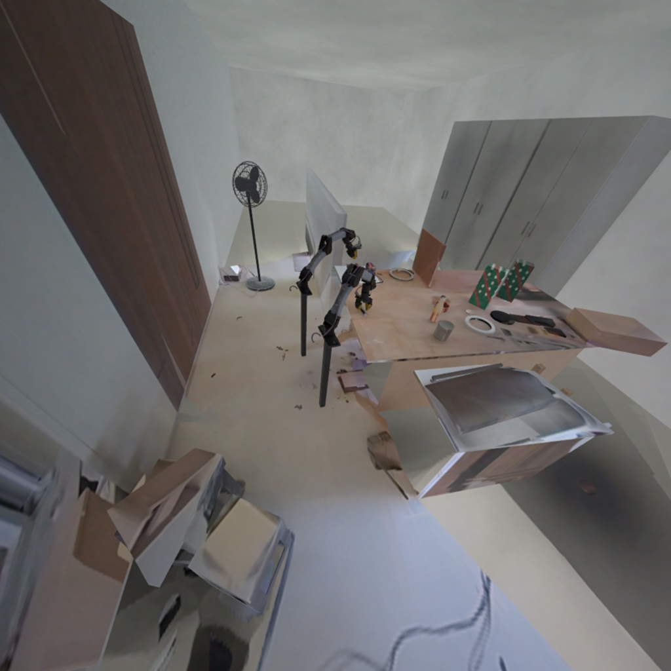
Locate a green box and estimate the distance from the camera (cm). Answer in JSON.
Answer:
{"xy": [492, 281], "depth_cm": 185.1}

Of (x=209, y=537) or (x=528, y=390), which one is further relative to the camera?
(x=528, y=390)

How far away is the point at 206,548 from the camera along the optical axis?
36.81 inches

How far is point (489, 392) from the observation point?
50.93 inches

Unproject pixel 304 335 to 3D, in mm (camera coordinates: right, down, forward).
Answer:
(-294, -3, 2278)

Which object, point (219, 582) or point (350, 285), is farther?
point (350, 285)

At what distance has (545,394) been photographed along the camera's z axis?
51.18 inches

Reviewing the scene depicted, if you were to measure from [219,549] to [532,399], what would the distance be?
1.605 metres

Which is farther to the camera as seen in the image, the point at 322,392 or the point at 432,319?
the point at 322,392

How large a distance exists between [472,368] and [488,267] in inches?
35.31

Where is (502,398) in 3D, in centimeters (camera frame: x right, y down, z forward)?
(88.2, 33.0, 126.9)

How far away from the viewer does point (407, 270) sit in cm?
238.2

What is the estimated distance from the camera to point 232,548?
941 mm

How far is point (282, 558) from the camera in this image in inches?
48.39

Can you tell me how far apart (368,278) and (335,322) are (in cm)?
39.0

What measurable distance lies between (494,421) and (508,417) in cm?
10.0

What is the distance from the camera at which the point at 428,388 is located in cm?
130.5

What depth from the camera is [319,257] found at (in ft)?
6.250
